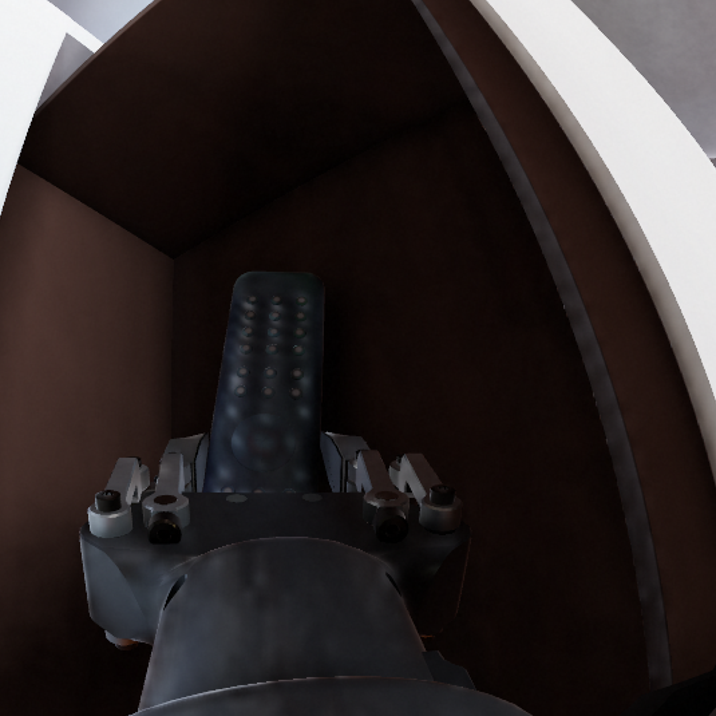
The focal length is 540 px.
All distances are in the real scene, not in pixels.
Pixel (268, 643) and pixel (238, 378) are eighteen centimetres apart.
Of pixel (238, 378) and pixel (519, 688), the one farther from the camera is pixel (238, 378).
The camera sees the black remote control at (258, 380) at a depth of twenty-three centimetres.
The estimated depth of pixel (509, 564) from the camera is twenty-one centimetres.
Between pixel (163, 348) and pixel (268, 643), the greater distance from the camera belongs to pixel (163, 348).
